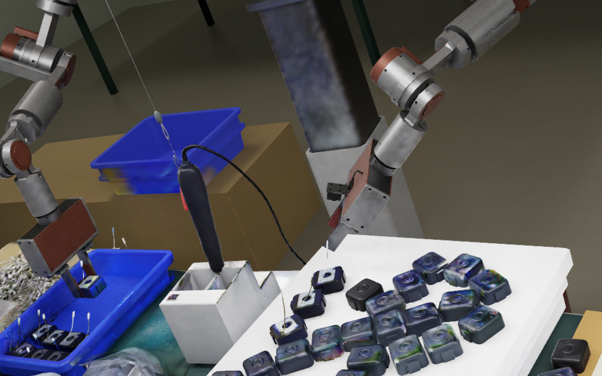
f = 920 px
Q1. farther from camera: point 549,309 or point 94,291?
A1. point 94,291

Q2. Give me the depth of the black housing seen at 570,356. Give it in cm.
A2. 133

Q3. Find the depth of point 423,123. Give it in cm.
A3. 145

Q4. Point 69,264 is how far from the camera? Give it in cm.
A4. 223

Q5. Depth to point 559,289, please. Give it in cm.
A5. 144

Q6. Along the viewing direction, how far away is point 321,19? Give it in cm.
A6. 175

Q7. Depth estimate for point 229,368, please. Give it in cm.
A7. 146

